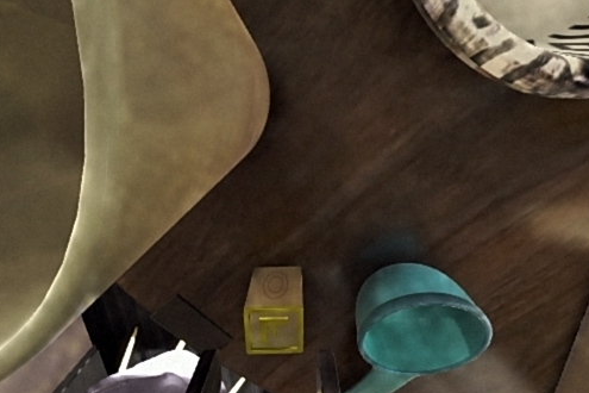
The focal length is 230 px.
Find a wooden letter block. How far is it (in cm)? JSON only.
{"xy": [277, 301], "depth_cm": 11.2}
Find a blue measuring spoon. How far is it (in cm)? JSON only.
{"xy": [446, 331], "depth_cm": 12.8}
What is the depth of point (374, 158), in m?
0.122
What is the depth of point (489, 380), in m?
0.166
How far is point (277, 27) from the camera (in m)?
0.105
